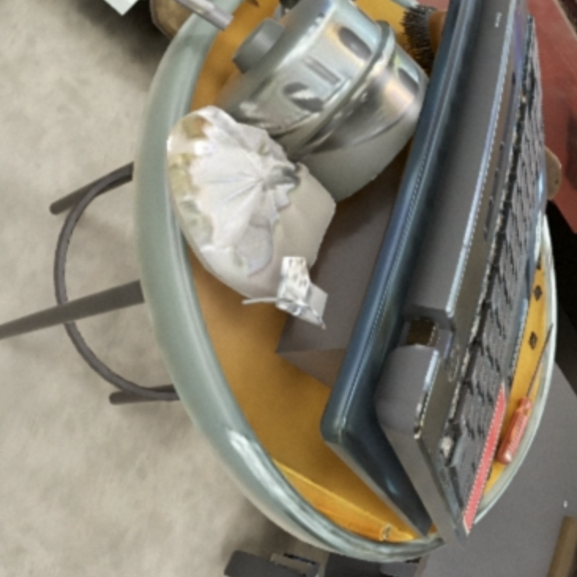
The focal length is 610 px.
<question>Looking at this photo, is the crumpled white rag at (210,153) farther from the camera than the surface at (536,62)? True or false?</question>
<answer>False.</answer>
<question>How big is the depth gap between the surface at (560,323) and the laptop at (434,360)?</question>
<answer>Just about 66 inches.</answer>
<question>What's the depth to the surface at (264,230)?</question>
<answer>Roughly 9 inches.</answer>
